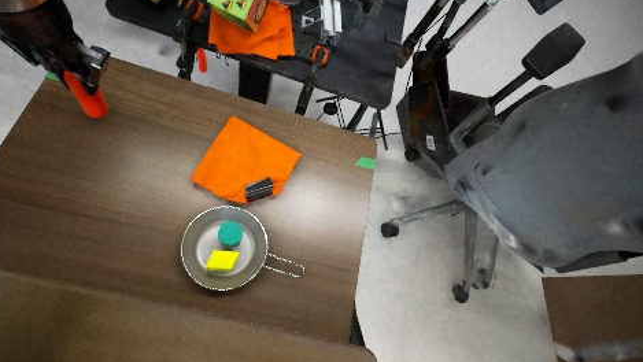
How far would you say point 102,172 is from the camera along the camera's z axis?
0.558 meters

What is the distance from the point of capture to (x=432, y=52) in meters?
0.734

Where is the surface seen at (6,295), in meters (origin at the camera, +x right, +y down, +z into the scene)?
(-0.348, 0.126, 0.366)

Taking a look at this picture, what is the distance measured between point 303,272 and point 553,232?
71.8 cm

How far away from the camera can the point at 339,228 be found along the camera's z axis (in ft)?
2.058

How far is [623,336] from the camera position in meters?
1.187

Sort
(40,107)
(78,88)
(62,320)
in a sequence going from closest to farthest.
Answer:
(62,320) → (78,88) → (40,107)

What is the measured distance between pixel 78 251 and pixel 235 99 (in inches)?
14.63

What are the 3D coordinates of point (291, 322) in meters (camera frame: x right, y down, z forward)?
(-0.050, 0.232, 0.550)

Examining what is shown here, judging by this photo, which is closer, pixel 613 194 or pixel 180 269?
pixel 180 269

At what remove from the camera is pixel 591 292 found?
130.7cm

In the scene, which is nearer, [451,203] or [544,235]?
[544,235]

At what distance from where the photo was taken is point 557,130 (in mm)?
737

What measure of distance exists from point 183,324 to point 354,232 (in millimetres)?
334

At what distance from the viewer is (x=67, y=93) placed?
589 millimetres

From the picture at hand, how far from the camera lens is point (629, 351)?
1.162 m

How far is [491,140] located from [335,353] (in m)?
0.779
